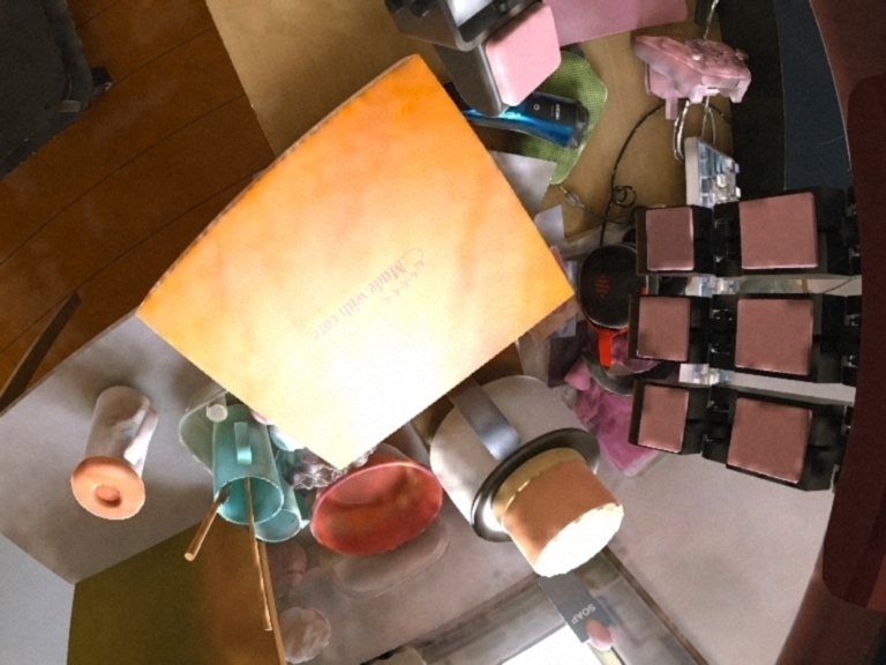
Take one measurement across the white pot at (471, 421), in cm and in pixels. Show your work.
Physical size ≈ 16.4 cm
Edge pixels: (447, 492), (560, 400)
Size in pixels = √((560 − 447)² + (492 − 400)²) = 146 px
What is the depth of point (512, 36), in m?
0.084
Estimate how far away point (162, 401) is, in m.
0.459
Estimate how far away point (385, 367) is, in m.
0.404
